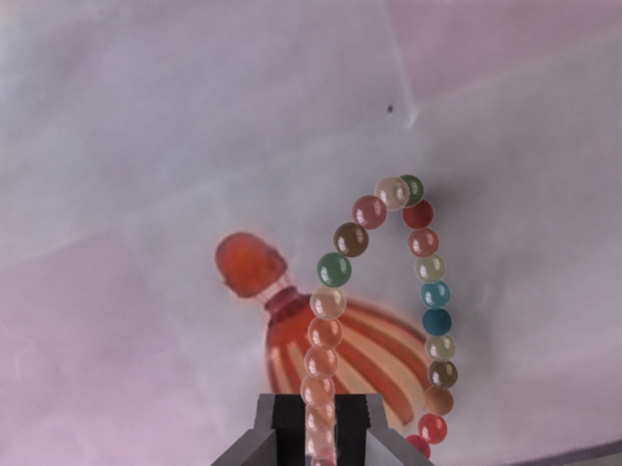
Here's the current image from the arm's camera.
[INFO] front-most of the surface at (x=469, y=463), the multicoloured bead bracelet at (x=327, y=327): The multicoloured bead bracelet at (x=327, y=327).
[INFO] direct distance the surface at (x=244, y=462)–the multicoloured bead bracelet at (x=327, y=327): 41mm.
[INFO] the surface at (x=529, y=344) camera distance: 172mm.
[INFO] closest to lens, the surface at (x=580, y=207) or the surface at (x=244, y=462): The surface at (x=244, y=462).
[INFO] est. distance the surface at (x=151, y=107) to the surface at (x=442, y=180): 96mm.
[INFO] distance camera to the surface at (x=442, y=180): 152mm.
